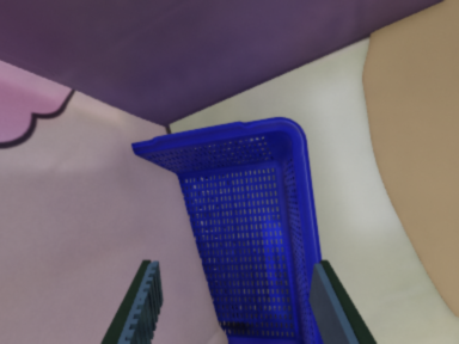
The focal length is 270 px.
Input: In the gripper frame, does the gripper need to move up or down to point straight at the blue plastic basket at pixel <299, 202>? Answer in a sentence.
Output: For pointing at the blue plastic basket at pixel <299, 202>, the required vertical shift in the gripper's own frame is down.
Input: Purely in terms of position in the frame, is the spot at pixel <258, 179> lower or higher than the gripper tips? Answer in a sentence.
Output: The spot at pixel <258, 179> is higher in the frame.
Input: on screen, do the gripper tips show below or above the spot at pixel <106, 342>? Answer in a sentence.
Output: In the image, the gripper tips are above the spot at pixel <106, 342>.
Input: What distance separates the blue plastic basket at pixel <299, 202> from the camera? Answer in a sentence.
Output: It's about 11.9 in away.
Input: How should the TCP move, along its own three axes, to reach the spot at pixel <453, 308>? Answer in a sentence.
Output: That's 11.1 in to the right, 7.5 in down and 6.0 in forward.
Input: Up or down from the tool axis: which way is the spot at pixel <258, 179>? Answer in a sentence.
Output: In the tool frame, pointing straight at the spot at pixel <258, 179> requires the gripper to move down.
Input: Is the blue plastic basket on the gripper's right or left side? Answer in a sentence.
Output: Pretty sure it's right.
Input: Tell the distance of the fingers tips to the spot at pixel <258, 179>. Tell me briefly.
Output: Looks like 11.8 in.
